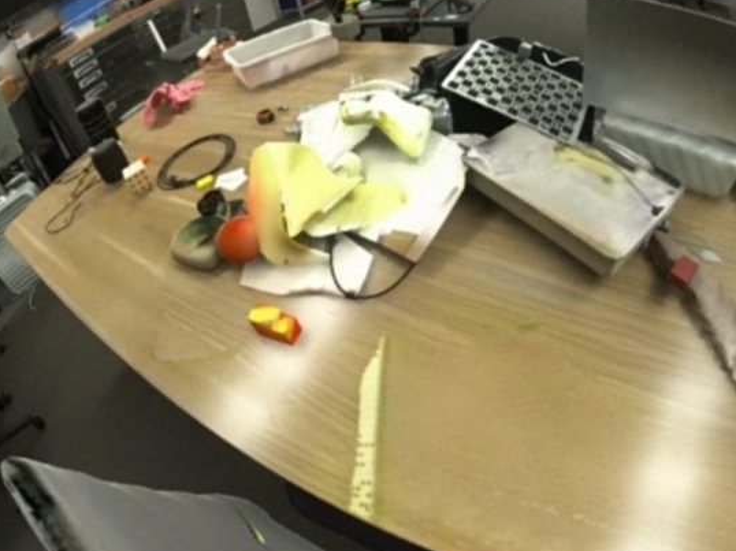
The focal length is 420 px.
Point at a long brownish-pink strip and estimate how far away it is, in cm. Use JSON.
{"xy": [712, 313], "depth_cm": 45.7}
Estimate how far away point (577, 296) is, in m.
0.54
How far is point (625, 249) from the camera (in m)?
0.48
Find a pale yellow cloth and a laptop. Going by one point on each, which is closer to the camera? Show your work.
Pale yellow cloth: pixel (297, 185), depth ≈ 59.9 cm
Laptop: pixel (635, 47), depth ≈ 54.4 cm
Comparison: 54.4 < 59.9
Closer: laptop
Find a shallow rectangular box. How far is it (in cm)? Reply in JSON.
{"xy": [605, 218], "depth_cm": 52.3}
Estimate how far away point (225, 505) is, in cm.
38.4
